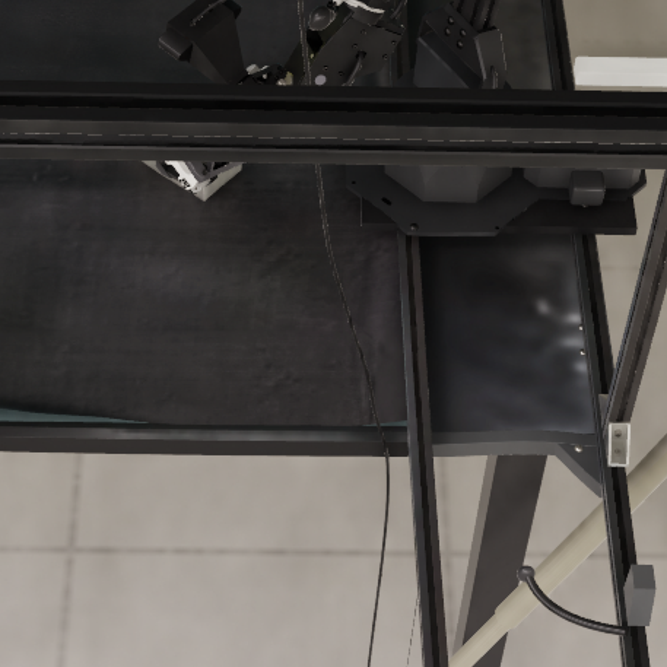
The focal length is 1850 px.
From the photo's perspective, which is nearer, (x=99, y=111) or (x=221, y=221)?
(x=99, y=111)

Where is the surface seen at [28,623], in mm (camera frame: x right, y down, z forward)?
(-391, 372, 2365)

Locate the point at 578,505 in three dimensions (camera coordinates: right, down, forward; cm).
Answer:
(33.3, 23.4, 250.7)

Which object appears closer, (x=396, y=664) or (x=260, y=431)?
(x=260, y=431)

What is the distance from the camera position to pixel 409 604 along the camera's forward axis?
2.40 metres

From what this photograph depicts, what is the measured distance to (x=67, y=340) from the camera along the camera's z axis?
1723 millimetres

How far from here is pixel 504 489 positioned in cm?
187.0

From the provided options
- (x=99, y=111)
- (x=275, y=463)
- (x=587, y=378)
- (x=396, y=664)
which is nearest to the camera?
(x=99, y=111)

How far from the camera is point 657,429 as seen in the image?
8.501 feet

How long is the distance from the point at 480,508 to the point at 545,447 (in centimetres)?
29.3

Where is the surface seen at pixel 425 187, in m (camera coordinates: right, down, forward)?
(0.089, -0.142, 1.797)

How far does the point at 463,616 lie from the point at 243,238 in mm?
570

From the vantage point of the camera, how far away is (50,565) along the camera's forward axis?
242.0cm

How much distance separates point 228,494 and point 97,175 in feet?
2.47

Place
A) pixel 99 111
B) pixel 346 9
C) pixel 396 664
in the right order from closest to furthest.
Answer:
pixel 99 111 < pixel 346 9 < pixel 396 664

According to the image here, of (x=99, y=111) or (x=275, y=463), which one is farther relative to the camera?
(x=275, y=463)

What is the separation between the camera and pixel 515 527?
6.320ft

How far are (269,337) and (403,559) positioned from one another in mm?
786

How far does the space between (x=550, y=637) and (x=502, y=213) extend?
77.7 cm

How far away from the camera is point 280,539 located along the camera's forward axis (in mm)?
2457

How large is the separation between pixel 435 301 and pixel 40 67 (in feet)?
1.66

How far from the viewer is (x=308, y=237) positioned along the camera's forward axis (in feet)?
5.95

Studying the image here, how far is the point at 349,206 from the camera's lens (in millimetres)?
1837
